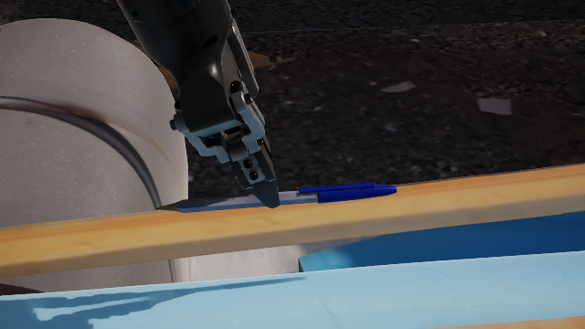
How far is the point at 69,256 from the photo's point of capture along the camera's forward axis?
791 mm

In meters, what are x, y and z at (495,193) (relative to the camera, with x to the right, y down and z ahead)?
(0.184, 0.026, 0.796)

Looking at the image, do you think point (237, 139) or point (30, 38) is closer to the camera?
point (237, 139)

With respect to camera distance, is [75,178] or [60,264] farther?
[75,178]

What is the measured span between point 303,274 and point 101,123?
0.55 metres

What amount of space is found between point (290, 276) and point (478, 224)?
2.749 ft

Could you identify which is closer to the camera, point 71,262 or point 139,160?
point 71,262

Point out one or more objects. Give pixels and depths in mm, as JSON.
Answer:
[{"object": "pen", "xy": [379, 191], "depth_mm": 548}]

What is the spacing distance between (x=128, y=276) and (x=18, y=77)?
338 millimetres

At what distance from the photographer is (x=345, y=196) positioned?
54.5 cm

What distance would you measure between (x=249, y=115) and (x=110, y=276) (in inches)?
19.96

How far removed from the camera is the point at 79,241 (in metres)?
0.79

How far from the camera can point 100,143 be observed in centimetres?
103.7

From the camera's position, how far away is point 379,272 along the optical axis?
0.58 metres

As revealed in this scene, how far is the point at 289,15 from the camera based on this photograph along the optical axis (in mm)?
2462

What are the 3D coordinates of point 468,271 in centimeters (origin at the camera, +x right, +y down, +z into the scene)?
(11.3, 6.9, 56.8)

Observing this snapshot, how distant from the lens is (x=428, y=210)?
799 millimetres

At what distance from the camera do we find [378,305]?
531mm
